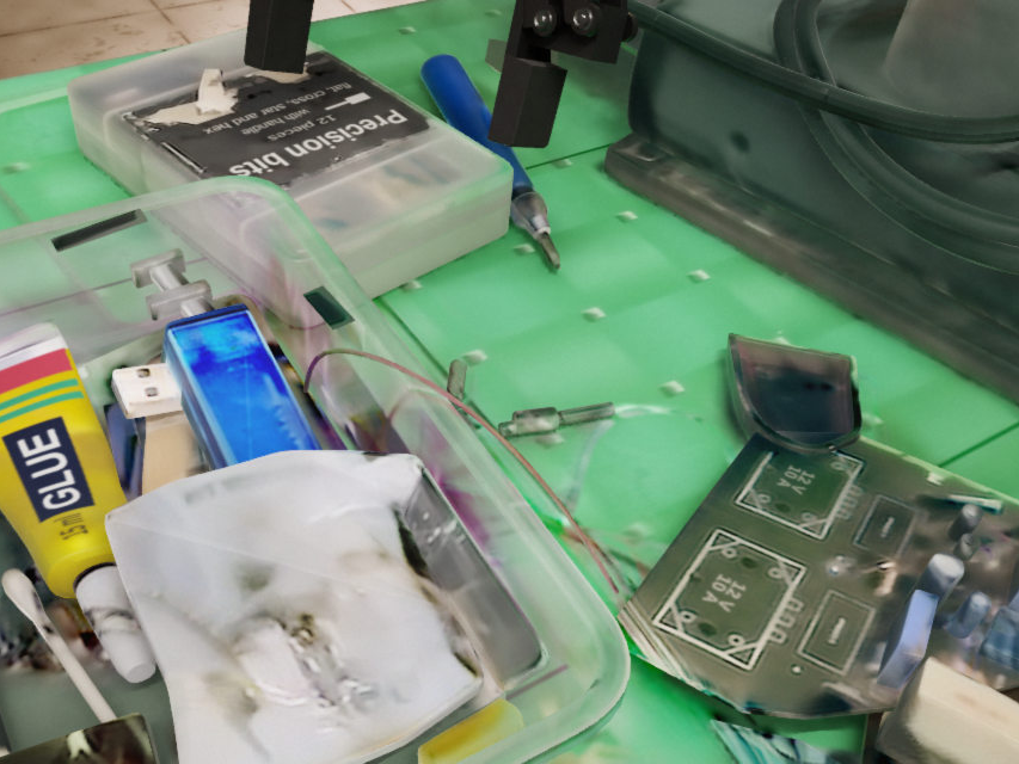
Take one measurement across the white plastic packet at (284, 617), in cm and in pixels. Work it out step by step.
Real size: about 5.3 cm
Edge pixels: (153, 655), (432, 575)
Size in pixels = sqrt((432 - 153)^2 + (655 - 575)^2) = 290 px
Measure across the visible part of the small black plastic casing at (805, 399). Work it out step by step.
Real size: about 3.4 cm
Edge pixels: (730, 386), (861, 410)
Size in pixels = sqrt((861 - 730)^2 + (410 - 386)^2) = 133 px
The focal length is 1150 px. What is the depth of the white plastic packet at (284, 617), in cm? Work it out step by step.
Depth = focal length * real size / size in pixels = 1150 * 5.3 / 290 = 21.0 cm
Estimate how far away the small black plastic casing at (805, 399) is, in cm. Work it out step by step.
Depth = focal length * real size / size in pixels = 1150 * 3.4 / 133 = 29.4 cm
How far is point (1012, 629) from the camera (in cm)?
23.9
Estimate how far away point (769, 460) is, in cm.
28.5
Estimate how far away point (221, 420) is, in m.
0.24
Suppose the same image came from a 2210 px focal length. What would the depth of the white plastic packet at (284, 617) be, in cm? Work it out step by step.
Depth = focal length * real size / size in pixels = 2210 * 5.3 / 290 = 40.4 cm
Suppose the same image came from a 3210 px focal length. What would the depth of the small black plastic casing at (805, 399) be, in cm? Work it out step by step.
Depth = focal length * real size / size in pixels = 3210 * 3.4 / 133 = 82.1 cm
